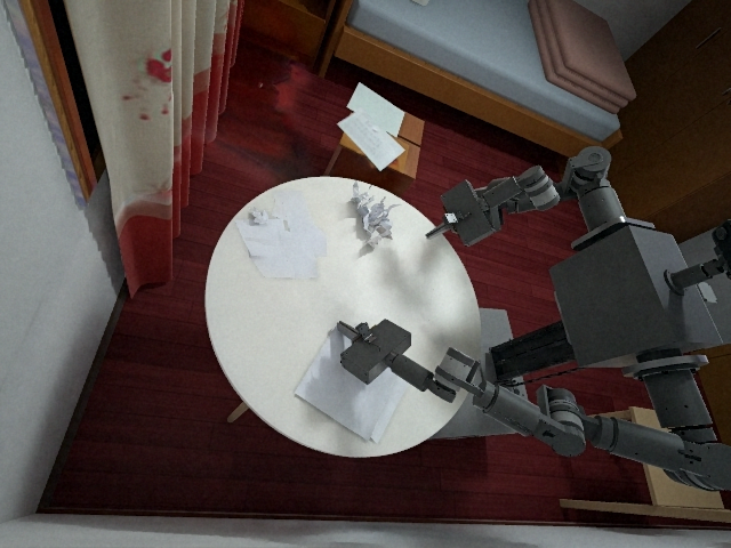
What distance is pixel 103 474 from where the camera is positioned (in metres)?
1.306

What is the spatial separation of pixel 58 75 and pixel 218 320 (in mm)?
534

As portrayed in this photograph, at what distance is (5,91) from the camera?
22.25 inches

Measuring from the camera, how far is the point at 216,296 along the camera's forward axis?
0.929 meters

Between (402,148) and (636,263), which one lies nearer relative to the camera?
(636,263)

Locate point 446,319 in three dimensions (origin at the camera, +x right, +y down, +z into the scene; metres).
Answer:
(0.239, 0.134, 1.171)

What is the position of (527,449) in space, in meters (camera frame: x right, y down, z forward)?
(0.819, 0.889, 2.002)

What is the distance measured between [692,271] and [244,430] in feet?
4.882

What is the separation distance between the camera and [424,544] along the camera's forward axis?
99.6cm

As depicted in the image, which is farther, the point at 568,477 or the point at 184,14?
the point at 568,477

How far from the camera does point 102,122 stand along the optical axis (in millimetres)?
783

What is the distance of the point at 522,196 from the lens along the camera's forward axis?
1.072m

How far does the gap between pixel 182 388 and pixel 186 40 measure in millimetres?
1174

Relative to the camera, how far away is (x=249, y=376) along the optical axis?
884 millimetres

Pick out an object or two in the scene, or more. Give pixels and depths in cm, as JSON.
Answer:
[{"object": "white sheet", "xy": [379, 111], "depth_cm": 191.0}]

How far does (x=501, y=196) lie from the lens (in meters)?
1.011

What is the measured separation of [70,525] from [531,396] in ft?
6.616
